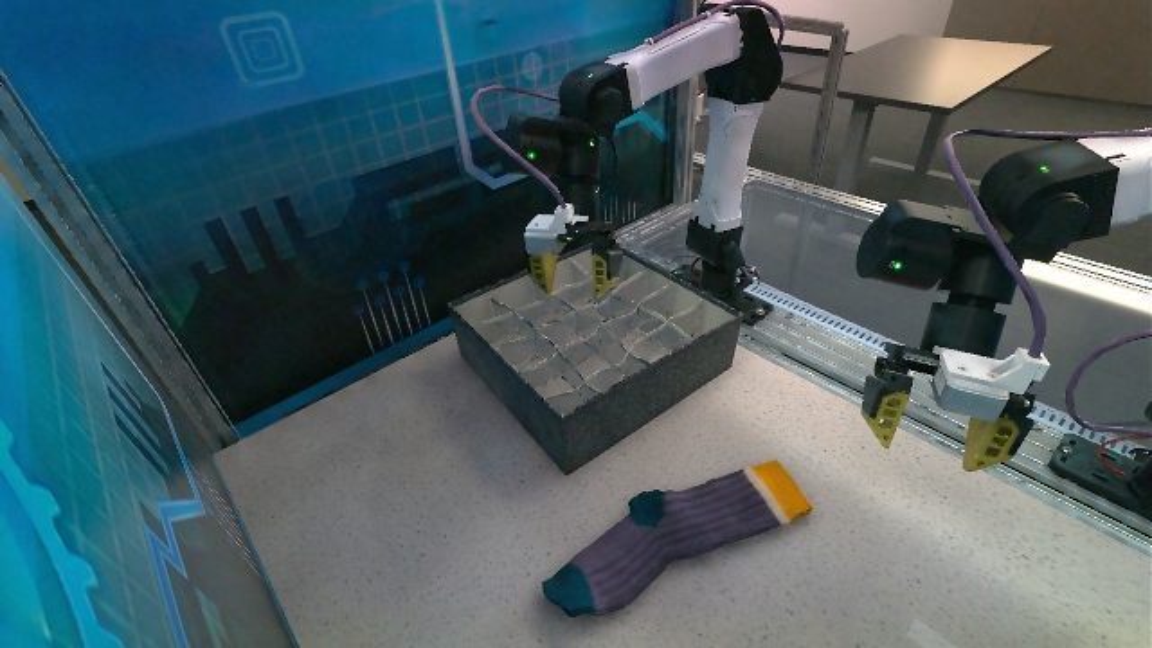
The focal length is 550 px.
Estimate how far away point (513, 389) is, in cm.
74.1
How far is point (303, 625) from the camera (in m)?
0.573
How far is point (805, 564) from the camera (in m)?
0.589
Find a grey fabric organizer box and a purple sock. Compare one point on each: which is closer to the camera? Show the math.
Grey fabric organizer box: pixel (575, 432), depth ≈ 67.0 cm
Purple sock: pixel (605, 573), depth ≈ 57.6 cm
Compare the depths: 57.6 < 67.0
Answer: purple sock
